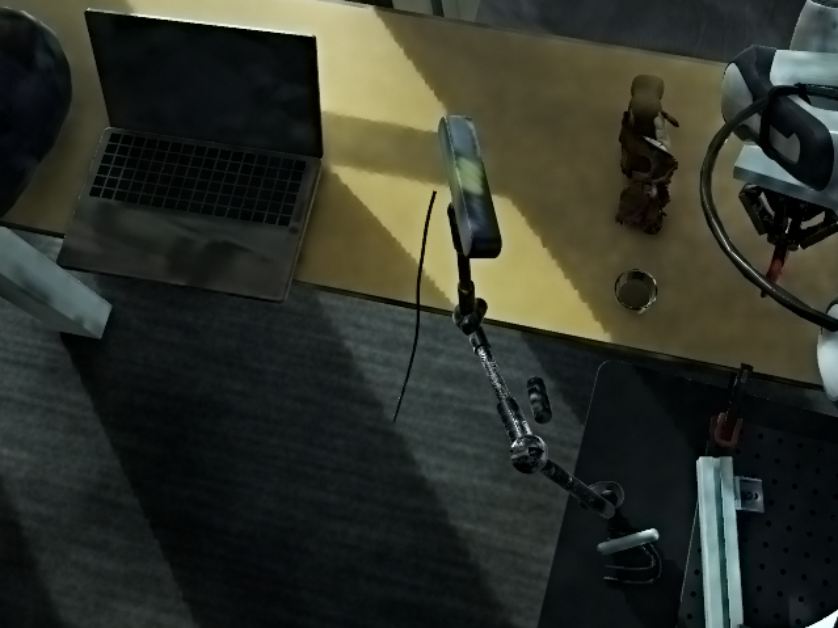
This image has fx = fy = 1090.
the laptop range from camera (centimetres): 156
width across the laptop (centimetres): 34
